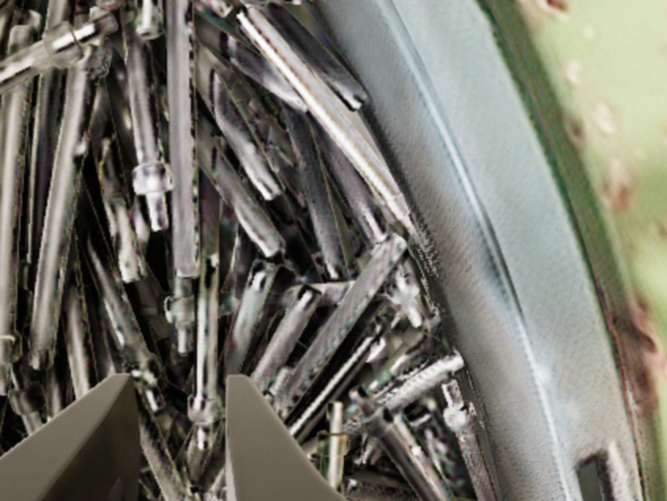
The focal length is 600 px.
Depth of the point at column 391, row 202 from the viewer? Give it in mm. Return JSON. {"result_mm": 149}
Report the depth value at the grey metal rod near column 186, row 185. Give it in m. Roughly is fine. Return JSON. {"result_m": 0.12}
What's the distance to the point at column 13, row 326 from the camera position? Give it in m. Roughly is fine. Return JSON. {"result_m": 0.11}
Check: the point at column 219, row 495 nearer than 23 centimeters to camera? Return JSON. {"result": true}
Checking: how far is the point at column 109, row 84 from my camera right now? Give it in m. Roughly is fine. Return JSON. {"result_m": 0.13}
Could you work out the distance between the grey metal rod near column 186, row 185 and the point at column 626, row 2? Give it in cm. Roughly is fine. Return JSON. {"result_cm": 9}
